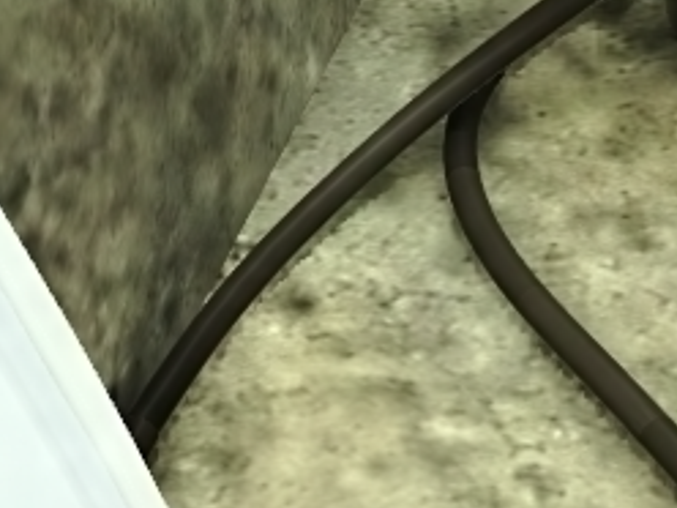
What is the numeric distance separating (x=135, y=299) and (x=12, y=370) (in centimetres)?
16.9

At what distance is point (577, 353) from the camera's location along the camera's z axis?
36.9cm

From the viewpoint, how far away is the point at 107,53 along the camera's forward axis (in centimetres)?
34.0

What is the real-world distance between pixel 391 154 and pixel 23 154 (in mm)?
122

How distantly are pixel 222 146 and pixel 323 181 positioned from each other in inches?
0.99

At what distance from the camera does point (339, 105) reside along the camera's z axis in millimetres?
448

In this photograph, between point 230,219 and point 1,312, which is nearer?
point 1,312

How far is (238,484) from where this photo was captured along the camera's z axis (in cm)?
36.2

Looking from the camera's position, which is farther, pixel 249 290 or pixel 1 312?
pixel 249 290

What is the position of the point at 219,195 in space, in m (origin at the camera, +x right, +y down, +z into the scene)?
(-0.025, -0.012, 0.403)

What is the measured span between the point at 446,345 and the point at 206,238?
0.06 meters

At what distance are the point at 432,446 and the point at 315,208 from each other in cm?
6.7

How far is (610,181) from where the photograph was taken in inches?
16.42

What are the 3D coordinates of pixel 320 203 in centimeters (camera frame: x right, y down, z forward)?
(-0.4, -1.1, 40.8)

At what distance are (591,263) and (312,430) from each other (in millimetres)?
71

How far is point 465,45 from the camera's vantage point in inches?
18.14

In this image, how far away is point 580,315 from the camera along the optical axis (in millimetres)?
387

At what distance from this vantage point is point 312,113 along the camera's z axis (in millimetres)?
447

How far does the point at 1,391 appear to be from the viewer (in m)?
0.19

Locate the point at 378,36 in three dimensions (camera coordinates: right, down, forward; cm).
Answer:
(1.0, -5.3, 46.7)
